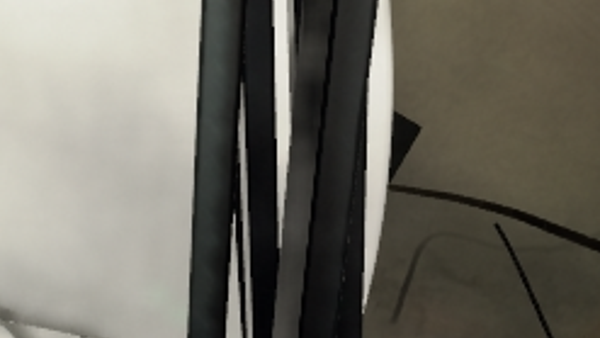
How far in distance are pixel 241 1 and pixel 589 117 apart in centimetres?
109.4

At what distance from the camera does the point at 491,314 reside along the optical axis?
1.15 meters

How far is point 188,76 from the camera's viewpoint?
313mm

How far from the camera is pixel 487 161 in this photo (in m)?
1.08

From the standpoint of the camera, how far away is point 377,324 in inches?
44.84

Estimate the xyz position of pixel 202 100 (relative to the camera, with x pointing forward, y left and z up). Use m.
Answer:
(0.073, 0.010, 0.007)

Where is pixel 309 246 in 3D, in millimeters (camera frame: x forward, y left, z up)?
(78, -1, -9)

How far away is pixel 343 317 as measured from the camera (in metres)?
0.11

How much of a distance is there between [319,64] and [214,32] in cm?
1.3

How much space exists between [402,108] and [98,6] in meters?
0.78

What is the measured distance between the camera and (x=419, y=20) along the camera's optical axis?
3.354 feet

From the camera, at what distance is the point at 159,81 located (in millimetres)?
313

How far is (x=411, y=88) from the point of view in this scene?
1.05 m

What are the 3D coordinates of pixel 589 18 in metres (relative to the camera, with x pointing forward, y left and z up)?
(1.041, -0.396, 0.205)

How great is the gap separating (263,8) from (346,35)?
0.03 metres

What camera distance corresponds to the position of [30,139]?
0.31m
